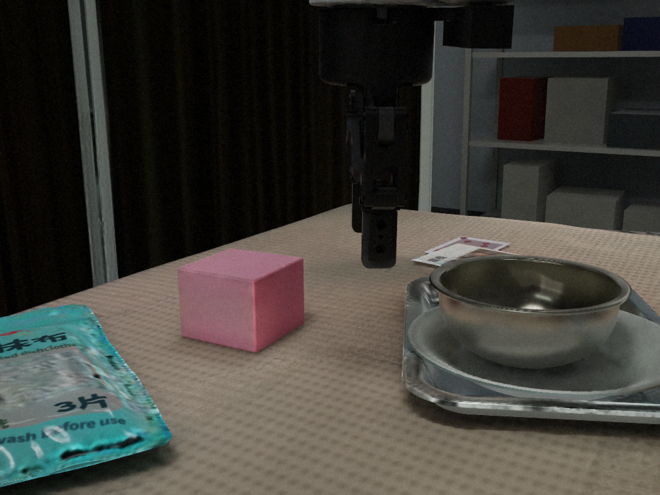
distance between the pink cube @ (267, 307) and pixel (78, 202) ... 767 millimetres.
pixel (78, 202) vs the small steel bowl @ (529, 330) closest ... The small steel bowl @ (529, 330).
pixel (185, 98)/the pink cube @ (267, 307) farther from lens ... Pixel (185, 98).
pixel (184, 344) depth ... 577 millimetres.
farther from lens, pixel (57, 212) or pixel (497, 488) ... Pixel (57, 212).
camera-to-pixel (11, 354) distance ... 497 millimetres.
